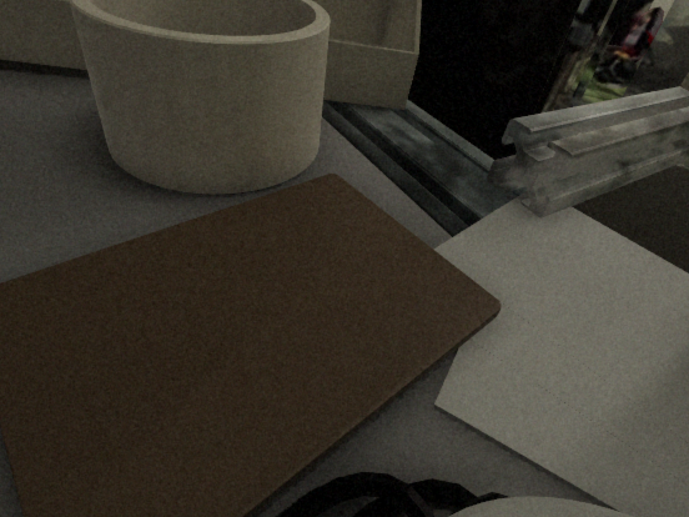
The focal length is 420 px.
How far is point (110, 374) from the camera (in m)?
0.09
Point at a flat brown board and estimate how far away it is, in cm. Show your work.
Position in the image: (251, 369)
Opposite edges: (9, 459), (495, 297)
Size in the image = √((495 − 9)² + (459 − 297)²) = 512 px
True size ≈ 11.2 cm
Depth = focal length × true size / size in the image = 420 × 11.2 / 512 = 9.2 cm
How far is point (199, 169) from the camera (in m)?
0.14
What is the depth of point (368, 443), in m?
0.09
